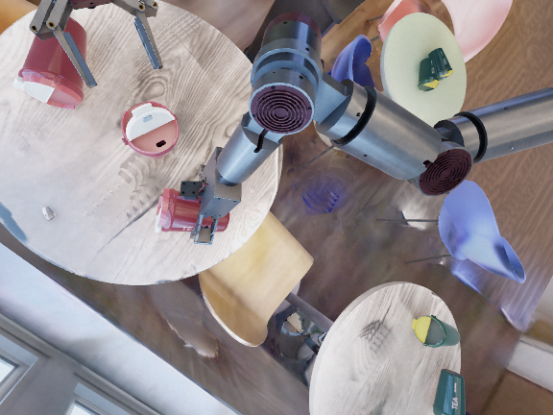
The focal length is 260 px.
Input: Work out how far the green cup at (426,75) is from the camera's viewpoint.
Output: 1.269 m.
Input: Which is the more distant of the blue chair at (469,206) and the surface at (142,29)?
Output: The blue chair at (469,206).
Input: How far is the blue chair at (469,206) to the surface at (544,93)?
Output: 1.481 m.
